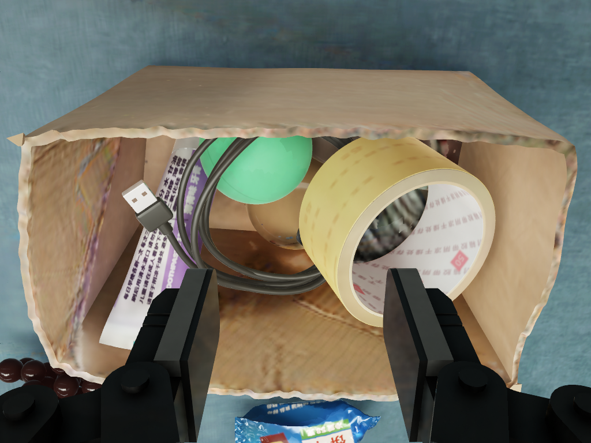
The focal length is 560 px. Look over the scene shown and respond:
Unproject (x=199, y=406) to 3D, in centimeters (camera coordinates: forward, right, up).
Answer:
(12.0, -2.1, -4.0)

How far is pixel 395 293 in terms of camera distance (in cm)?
13.2

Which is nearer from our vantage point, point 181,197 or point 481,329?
point 181,197

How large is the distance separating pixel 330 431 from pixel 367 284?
20.8 cm

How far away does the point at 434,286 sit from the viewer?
0.308m

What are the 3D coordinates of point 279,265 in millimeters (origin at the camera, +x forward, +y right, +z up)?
(378, -11, -30)

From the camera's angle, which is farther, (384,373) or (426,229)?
(426,229)

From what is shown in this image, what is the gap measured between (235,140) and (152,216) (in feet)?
0.185

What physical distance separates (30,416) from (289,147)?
0.222m

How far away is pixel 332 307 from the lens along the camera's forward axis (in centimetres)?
34.3

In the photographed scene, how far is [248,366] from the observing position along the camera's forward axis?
298 millimetres

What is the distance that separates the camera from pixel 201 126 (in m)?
0.223

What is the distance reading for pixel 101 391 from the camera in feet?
0.323

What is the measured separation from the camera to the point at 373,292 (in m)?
0.309

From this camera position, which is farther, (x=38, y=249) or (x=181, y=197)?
(x=181, y=197)

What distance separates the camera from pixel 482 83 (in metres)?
0.335

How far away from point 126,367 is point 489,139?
0.574 ft
